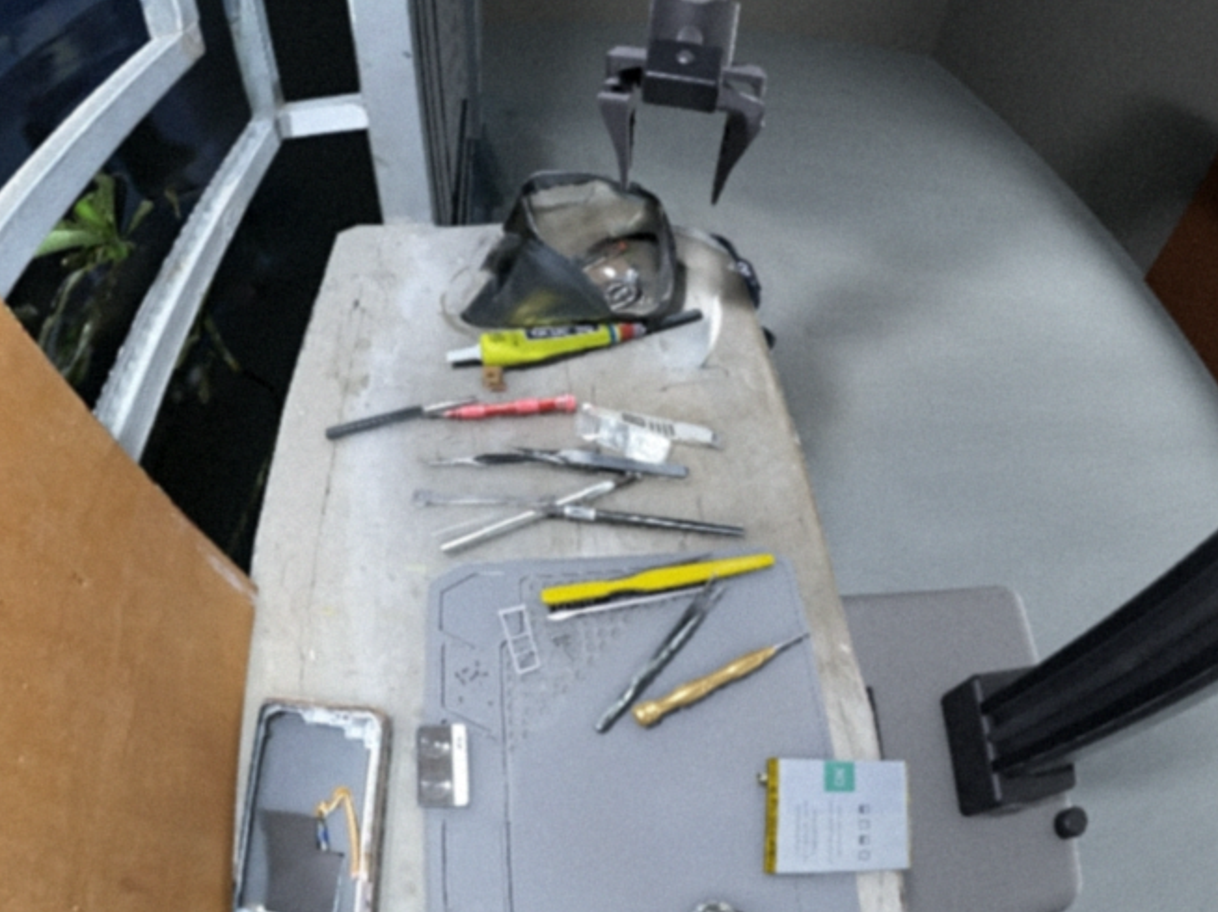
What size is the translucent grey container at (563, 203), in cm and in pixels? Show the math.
True size ≈ 14.9 cm
Edges: (490, 250), (676, 250)
Size in pixels = 676 - 490 = 186 px
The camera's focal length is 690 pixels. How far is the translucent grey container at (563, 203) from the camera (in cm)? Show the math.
Distance from the camera = focal length * true size / size in pixels = 690 * 14.9 / 186 = 55.3 cm
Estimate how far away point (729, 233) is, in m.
1.572
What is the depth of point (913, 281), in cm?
151.4
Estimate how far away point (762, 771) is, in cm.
35.2
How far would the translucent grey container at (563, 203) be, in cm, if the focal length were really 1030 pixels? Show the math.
Distance from the camera = focal length * true size / size in pixels = 1030 * 14.9 / 186 = 82.5 cm
